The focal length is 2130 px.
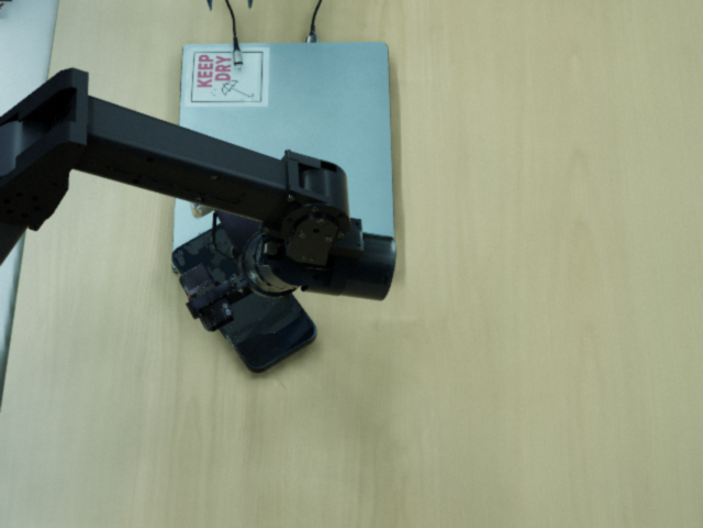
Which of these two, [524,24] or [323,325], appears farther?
[524,24]

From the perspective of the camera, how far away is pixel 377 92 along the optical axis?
2.31m

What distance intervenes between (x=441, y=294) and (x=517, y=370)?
0.395 ft

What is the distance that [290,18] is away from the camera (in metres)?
2.42

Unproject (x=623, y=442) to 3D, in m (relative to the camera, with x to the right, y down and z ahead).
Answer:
(0.261, 0.172, 2.051)

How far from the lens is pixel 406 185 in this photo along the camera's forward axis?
226.0 cm

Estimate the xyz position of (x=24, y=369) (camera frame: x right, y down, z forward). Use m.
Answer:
(-0.322, 0.103, 2.105)

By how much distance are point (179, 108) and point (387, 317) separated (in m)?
0.35

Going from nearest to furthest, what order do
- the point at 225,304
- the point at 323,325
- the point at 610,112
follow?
1. the point at 225,304
2. the point at 323,325
3. the point at 610,112

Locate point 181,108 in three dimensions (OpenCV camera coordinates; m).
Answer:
(-0.183, -0.168, 2.301)

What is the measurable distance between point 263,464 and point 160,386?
5.41 inches

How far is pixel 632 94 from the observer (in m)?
2.35

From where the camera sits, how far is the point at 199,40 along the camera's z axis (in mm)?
2397

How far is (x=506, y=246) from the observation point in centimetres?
220.6

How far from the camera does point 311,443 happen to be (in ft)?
6.72

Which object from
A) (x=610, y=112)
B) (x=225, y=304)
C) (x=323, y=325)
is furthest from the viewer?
(x=610, y=112)

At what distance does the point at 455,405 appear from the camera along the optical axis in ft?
6.82

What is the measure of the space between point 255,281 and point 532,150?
454 millimetres

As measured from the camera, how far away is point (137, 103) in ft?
7.66

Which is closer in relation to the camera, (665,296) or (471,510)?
(471,510)

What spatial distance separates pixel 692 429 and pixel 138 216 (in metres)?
0.61

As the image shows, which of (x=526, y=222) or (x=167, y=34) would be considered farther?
(x=167, y=34)

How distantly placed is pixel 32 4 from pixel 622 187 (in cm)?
70.8
